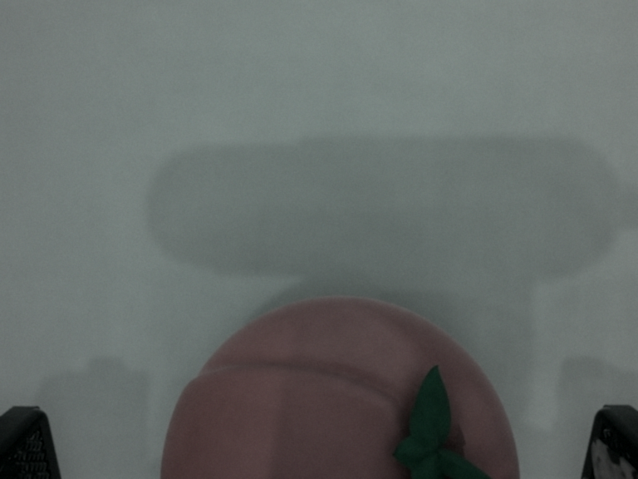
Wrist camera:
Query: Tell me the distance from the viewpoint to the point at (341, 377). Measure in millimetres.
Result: 92 mm from the camera.
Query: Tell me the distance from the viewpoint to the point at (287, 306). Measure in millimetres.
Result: 111 mm from the camera.
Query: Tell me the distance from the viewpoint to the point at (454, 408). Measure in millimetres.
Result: 95 mm from the camera.
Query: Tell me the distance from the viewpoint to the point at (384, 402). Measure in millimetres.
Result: 90 mm from the camera.
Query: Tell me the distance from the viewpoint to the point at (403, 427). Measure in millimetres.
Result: 90 mm from the camera.
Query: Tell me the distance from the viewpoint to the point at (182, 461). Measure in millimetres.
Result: 96 mm from the camera.
